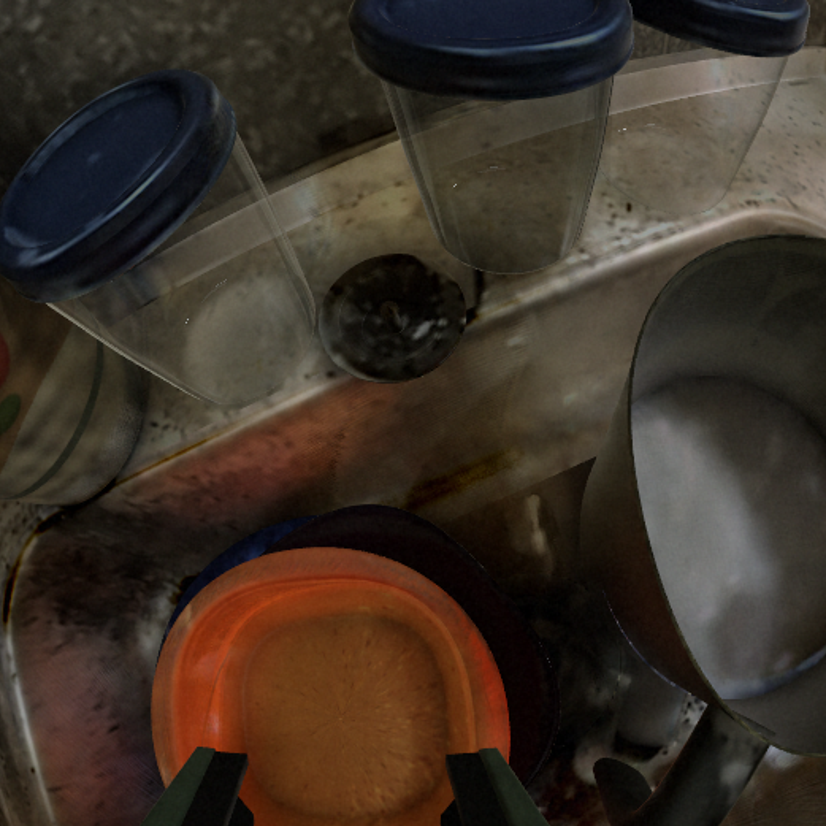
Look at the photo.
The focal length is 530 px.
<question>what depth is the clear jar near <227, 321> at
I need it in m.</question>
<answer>Maybe 0.157m.</answer>
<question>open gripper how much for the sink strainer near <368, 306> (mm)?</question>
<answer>Around 56mm across.</answer>
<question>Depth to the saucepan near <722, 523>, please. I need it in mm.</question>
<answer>It's about 208mm away.</answer>
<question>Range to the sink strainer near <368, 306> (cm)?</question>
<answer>20.8cm from the camera.</answer>
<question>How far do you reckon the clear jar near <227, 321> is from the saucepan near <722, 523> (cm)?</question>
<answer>Somewhere around 22.9cm.</answer>
